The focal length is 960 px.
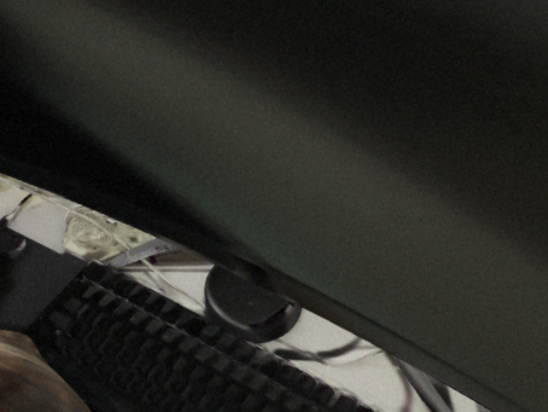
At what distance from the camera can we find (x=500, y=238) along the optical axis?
689 millimetres

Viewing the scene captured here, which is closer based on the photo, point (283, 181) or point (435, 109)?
point (435, 109)

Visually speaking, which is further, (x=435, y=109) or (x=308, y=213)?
(x=308, y=213)

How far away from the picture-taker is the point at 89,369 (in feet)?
2.990

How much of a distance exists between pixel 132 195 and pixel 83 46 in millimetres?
147

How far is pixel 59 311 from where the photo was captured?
37.34 inches

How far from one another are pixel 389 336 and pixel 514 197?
0.193 m

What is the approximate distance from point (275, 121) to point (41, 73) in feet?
0.784

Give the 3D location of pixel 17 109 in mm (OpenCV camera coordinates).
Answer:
(-240, -90, 900)

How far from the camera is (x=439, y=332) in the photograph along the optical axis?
76.8 cm

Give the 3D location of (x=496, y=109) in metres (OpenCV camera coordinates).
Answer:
(0.150, -0.065, 0.641)

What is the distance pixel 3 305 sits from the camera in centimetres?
98.8

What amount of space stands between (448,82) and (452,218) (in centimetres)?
10.8

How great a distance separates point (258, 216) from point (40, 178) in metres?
0.246

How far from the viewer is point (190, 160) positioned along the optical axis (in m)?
0.828

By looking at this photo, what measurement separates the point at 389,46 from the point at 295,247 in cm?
21.8

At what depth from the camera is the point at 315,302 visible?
2.730ft

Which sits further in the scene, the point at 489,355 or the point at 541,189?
the point at 489,355

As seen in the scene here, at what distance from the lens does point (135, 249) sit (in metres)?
1.010

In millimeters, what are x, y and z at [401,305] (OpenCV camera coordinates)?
(104, 81, 778)

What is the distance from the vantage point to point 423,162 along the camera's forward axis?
2.288ft
